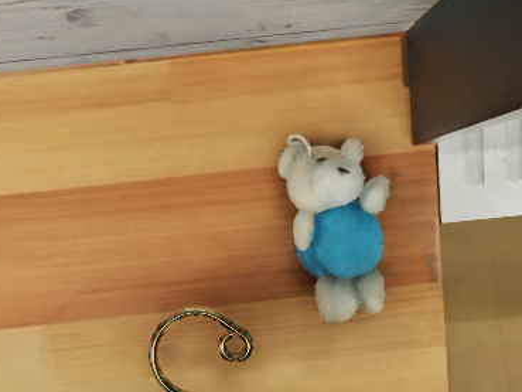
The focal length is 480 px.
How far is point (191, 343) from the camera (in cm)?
22.3
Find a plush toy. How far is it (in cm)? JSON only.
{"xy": [328, 179], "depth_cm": 17.6}
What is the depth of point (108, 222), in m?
0.21
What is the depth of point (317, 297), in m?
0.20
